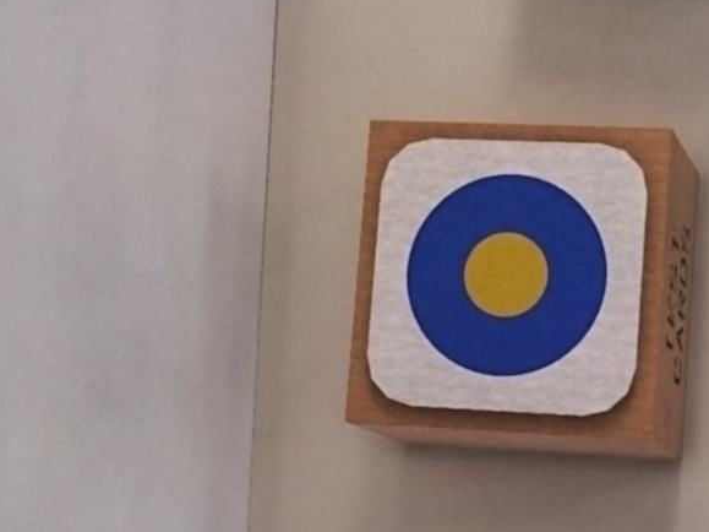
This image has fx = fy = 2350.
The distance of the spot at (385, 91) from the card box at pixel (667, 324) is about 21.8 centimetres.
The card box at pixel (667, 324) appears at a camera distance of 106.0 centimetres.
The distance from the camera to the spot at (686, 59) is 115.7 centimetres.
